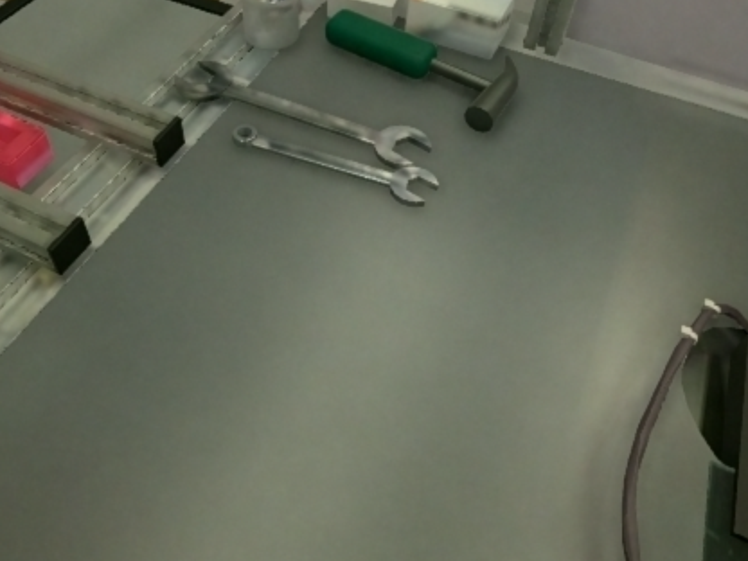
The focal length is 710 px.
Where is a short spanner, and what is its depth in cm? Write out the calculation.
Position in the image: (276, 146)
Opposite edges: (234, 141), (408, 185)
Apparent size = sqrt((408 - 234)**2 + (185 - 141)**2) = 179 px
True size ~ 13.1 cm
Distance from the camera = focal length * true size / apparent size = 710 * 13.1 / 179 = 52.0 cm
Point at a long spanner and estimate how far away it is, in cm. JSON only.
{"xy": [391, 139], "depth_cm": 52.7}
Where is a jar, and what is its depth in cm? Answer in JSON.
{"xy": [274, 13], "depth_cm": 57.9}
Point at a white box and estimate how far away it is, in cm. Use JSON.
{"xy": [445, 22], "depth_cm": 59.9}
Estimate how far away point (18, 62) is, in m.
0.549
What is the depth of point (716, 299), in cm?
44.5
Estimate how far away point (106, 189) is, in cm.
50.3
